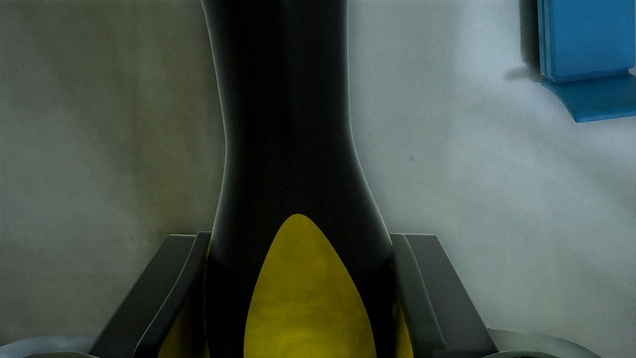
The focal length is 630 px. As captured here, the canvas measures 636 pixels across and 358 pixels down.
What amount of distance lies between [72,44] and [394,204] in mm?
63

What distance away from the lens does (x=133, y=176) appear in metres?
0.115

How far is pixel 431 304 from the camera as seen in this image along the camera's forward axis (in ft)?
0.221

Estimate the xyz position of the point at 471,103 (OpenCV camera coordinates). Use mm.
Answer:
(27, -13, 111)

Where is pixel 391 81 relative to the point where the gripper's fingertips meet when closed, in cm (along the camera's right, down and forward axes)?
(1.5, -3.4, 1.5)

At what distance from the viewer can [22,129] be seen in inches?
4.45

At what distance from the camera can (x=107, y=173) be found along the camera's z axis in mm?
115

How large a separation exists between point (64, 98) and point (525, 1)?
0.266 feet

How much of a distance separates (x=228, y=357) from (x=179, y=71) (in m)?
0.053

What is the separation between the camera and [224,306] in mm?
77

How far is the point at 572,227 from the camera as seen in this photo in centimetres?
11.6

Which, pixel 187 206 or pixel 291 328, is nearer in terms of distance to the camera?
pixel 291 328

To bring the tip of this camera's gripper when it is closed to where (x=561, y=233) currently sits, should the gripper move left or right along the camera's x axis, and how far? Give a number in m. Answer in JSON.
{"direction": "right", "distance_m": 0.047}

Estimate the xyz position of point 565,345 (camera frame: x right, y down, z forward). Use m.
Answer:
(0.025, 0.017, 0.064)

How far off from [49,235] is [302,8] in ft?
0.236

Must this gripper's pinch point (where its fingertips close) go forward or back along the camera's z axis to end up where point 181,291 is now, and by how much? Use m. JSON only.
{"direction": "back", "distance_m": 0.024}

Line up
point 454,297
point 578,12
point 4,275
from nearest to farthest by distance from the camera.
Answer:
1. point 454,297
2. point 578,12
3. point 4,275

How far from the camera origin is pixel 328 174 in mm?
78

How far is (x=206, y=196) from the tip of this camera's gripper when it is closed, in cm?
3.1

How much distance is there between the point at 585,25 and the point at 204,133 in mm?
65

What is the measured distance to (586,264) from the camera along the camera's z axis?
117 millimetres

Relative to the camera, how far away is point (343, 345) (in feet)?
0.252

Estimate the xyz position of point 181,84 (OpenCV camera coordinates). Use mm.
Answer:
(-24, -16, 111)

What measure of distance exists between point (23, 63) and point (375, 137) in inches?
2.47

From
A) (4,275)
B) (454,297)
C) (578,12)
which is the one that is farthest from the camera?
(4,275)

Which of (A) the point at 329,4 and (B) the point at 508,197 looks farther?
(B) the point at 508,197
